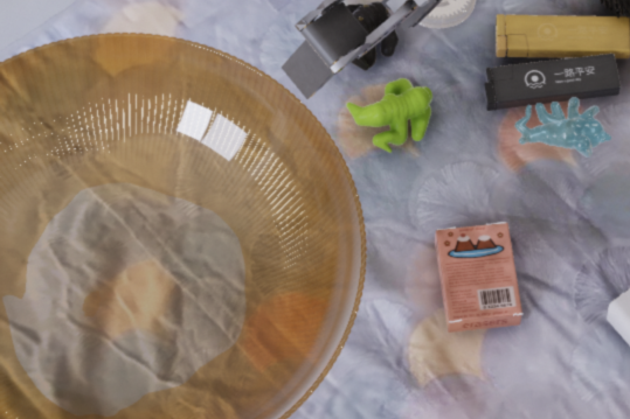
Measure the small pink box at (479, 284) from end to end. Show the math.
True size ≈ 6.0 cm
Opposite edges: (471, 226), (486, 329)
Apparent size = √((486 - 471)² + (329 - 226)²) = 104 px
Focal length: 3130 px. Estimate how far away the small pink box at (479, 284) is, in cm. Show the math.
Distance = focal length · true size / apparent size = 3130 · 6.0 / 104 = 180.6 cm
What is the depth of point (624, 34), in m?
1.857
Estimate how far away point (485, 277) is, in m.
1.776
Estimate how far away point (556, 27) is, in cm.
185.7
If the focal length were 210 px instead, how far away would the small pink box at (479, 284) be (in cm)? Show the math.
Distance = focal length · true size / apparent size = 210 · 6.0 / 104 = 12.1 cm
